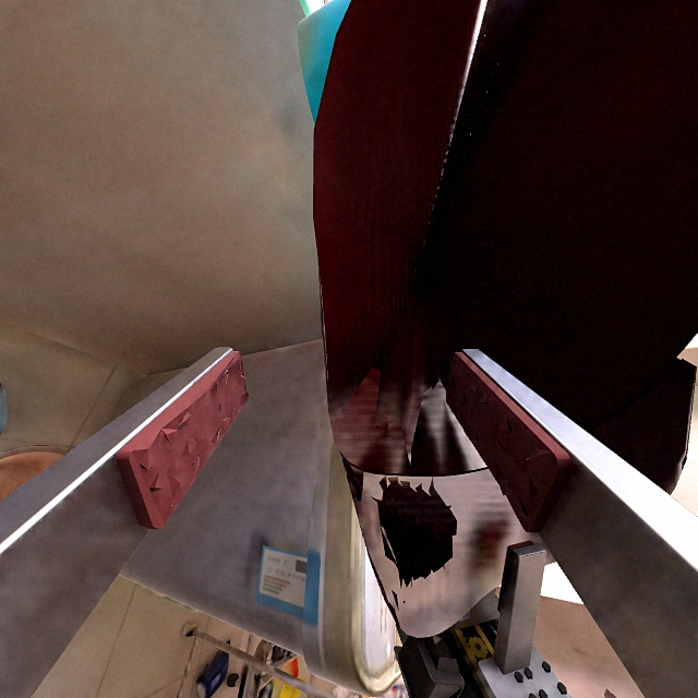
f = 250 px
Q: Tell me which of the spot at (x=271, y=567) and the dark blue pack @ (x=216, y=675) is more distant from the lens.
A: The dark blue pack @ (x=216, y=675) is more distant.
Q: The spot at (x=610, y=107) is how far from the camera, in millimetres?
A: I'd say 77 mm.
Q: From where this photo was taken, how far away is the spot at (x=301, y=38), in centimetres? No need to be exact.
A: It's roughly 14 cm from the lens.
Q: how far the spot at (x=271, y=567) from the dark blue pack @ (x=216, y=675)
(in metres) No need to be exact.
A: It comes to 1.01 m.
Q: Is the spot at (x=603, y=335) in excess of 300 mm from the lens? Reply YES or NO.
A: NO
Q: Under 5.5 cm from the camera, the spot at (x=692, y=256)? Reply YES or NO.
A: NO
